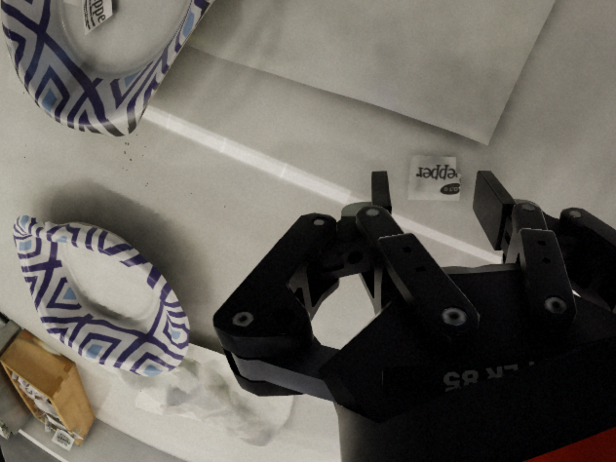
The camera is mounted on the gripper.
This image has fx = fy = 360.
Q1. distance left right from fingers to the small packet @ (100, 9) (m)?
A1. 0.174 left

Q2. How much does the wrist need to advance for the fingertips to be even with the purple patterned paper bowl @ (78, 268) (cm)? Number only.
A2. 1.9

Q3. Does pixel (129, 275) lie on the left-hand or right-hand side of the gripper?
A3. left

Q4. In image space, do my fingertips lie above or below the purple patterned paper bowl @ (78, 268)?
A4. Above.

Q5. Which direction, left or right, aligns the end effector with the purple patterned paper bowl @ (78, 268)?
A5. left

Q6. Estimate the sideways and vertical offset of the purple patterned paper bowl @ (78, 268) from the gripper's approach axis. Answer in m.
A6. 0.264 left and 0.082 down

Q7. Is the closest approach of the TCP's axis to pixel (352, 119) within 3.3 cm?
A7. No.

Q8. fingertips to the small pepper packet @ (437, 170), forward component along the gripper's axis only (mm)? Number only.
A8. 13

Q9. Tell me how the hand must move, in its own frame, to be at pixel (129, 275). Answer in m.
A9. 0.207 left, 0.082 down and 0.019 forward

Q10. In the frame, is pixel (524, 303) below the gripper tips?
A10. Yes.

